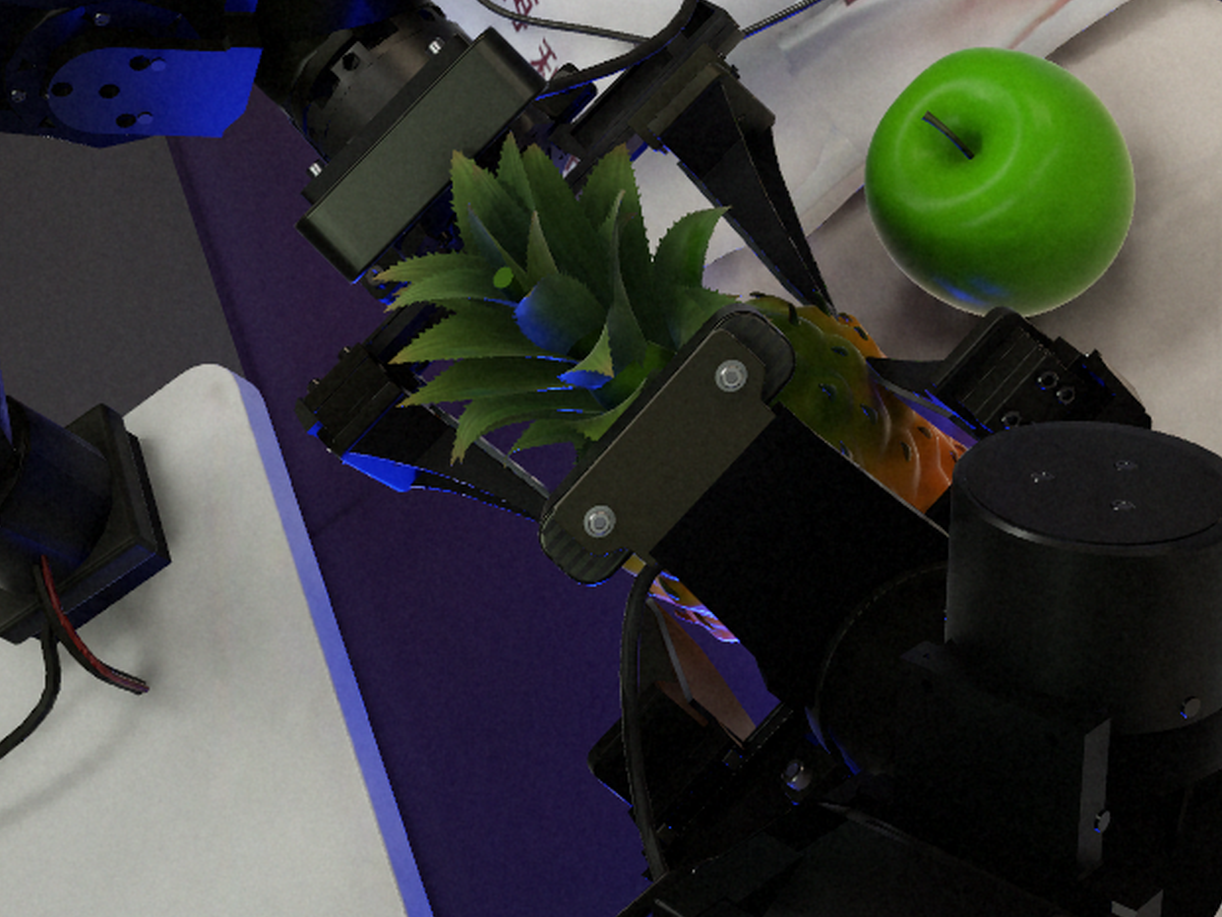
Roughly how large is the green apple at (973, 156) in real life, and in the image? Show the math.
Actual size ≈ 8.1 cm
Opposite edges: (905, 88), (1095, 279)
Size in the image = √((1095 - 905)² + (279 - 88)²) = 269 px
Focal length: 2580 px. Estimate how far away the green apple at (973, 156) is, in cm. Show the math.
Distance = focal length · actual size / size in the image = 2580 · 8.1 / 269 = 77.7 cm
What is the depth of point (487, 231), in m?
0.630
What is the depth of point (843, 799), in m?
0.543
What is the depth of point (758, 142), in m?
0.778
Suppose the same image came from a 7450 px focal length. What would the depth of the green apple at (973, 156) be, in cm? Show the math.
Distance = focal length · actual size / size in the image = 7450 · 8.1 / 269 = 224.3 cm
